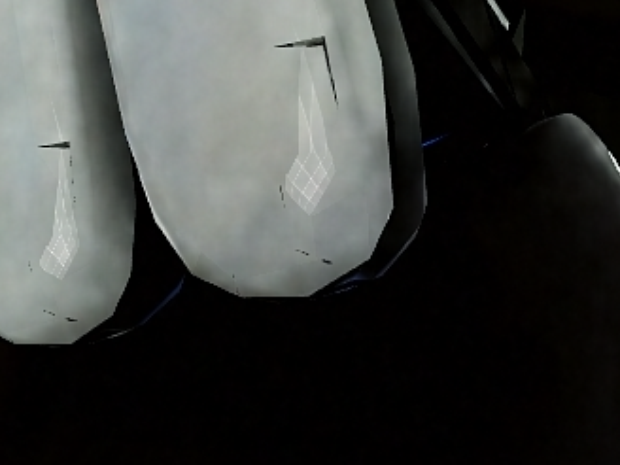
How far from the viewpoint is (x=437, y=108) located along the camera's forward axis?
3.21 inches

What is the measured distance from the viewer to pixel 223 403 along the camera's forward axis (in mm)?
79

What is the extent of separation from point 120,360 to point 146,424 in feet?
0.035

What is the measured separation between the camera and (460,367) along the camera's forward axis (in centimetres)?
6.8

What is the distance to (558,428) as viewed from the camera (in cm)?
6.2

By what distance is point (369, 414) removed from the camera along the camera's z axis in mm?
69

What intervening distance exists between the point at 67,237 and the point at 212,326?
35 mm

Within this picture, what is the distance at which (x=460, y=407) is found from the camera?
6.6 centimetres

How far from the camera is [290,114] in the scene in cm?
4.3

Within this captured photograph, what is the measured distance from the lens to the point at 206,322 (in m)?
0.087

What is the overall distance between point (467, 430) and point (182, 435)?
2.9cm

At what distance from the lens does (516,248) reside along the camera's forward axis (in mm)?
73

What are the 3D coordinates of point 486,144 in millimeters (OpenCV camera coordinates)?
(18, -9, 90)

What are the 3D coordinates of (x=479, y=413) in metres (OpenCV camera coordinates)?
(0.012, 0.013, 0.065)

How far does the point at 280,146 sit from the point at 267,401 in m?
0.038

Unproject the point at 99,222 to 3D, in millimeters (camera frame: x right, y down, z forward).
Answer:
(-14, -1, 55)
